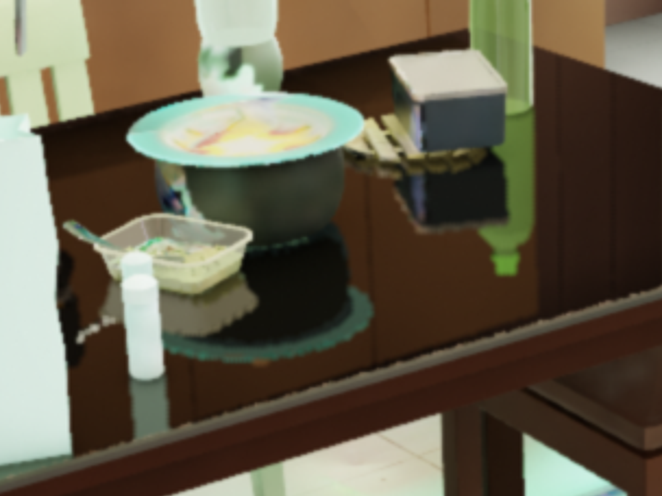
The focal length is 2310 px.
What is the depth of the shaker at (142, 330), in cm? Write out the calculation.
True span ≈ 9.8 cm
Endpoints: (138, 274), (146, 378)
Span in pixels = √((146 - 138)² + (378 - 274)²) = 104 px
Distance from the camera = focal length · true span / span in pixels = 2310 · 9.8 / 104 = 217.7 cm
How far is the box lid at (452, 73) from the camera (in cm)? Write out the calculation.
True span ≈ 11.8 cm
Endpoints: (398, 79), (496, 70)
Span in pixels = √((496 - 398)² + (79 - 70)²) = 98 px
Distance from the camera = focal length · true span / span in pixels = 2310 · 11.8 / 98 = 278.1 cm
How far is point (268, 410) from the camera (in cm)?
209.4
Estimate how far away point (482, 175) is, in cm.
265.6
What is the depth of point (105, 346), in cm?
223.5
